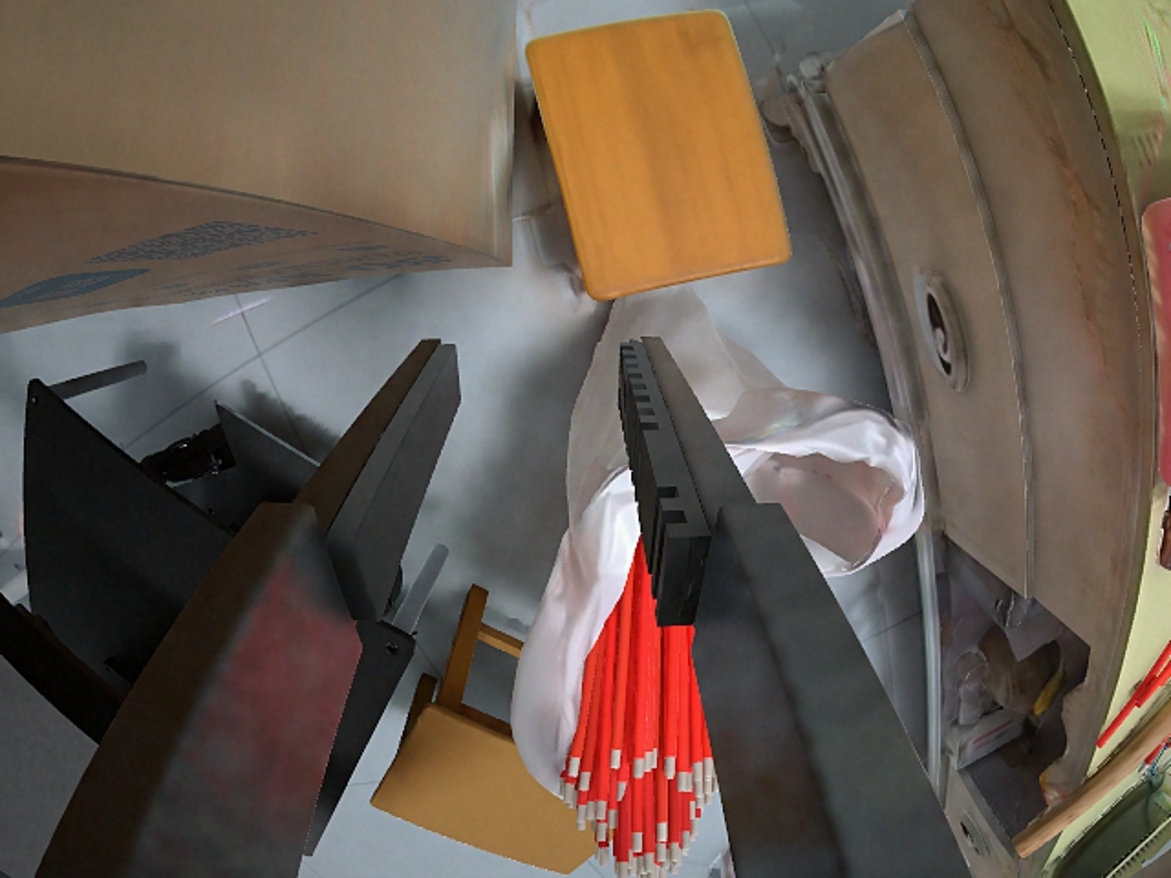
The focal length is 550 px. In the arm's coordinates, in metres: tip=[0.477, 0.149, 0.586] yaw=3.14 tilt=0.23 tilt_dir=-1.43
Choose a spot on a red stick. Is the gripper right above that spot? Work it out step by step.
Red stick: at (586, 692)
Going straight down, the gripper lands at: (580, 299)
Error right in the picture ≈ 0.008 m
Error up in the picture ≈ -0.274 m
Picture right, in the arm's axes = (cos(yaw), sin(yaw)) = (cos(3.14), sin(3.14)) = (-1.000, 0.002)
Picture up, in the arm's axes = (-sin(yaw), cos(yaw)) = (-0.002, -1.000)
Move = error right × picture right + error up × picture up = 0.008 × (-1.000, 0.002) + (-0.274) × (-0.002, -1.000) = (-0.007, 0.274) m
Goal = tip + move = (0.477, 0.149) + (-0.007, 0.274) = (0.470, 0.423) m
Length of the move = √((-0.007)² + 0.274²) = 0.274 m
Lined up (within 0.02 m)? 0.274 ≥ 0.02, so no
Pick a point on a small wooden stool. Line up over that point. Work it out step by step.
Small wooden stool: at (650, 112)
Going straight down, the gripper lands at: (580, 299)
Error right in the picture ≈ 0.060 m
Error up in the picture ≈ 0.163 m
Picture right, in the arm's axes = (cos(yaw), sin(yaw)) = (cos(3.14), sin(3.14)) = (-1.000, 0.002)
Picture up, in the arm's axes = (-sin(yaw), cos(yaw)) = (-0.002, -1.000)
Move = error right × picture right + error up × picture up = 0.060 × (-1.000, 0.002) + 0.163 × (-0.002, -1.000) = (-0.060, -0.163) m
Goal = tip + move = (0.477, 0.149) + (-0.060, -0.163) = (0.417, -0.014) m
Length of the move = √((-0.060)² + (-0.163)²) = 0.174 m
Lined up already (within 0.02 m)? 0.174 ≥ 0.02, so no
